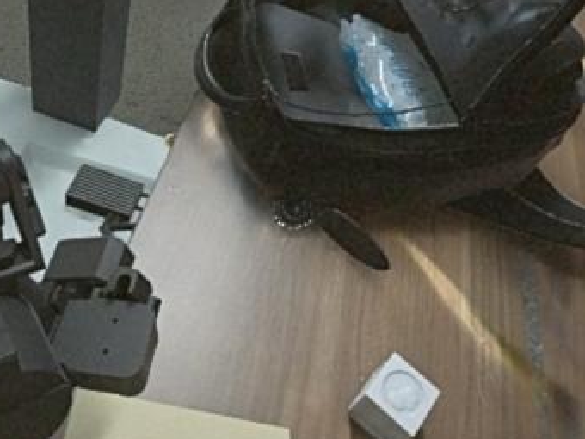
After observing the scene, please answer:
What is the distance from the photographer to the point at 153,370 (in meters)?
0.605

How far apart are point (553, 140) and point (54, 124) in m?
0.990

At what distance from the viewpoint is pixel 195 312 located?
64.5 cm

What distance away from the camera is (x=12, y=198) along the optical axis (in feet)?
1.103

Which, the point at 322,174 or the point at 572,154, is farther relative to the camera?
the point at 572,154

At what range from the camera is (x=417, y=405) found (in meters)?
0.601

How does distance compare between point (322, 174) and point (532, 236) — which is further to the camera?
point (532, 236)

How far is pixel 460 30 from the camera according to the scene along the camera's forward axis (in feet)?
2.347

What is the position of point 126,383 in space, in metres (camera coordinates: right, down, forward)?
(-0.099, 0.095, 0.396)

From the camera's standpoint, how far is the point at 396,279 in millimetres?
731

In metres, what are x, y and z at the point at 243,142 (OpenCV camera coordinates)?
(-0.055, -0.089, 0.714)

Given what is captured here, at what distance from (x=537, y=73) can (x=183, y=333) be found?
1.559 feet

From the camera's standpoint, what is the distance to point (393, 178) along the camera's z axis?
705 mm

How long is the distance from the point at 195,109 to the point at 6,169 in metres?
0.472

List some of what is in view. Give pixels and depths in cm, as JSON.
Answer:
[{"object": "black backpack", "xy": [517, 6], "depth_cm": 65.6}, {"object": "small white block", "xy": [396, 383], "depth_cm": 60.7}]

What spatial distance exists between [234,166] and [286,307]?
0.600 ft

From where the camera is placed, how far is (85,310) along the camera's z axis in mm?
411
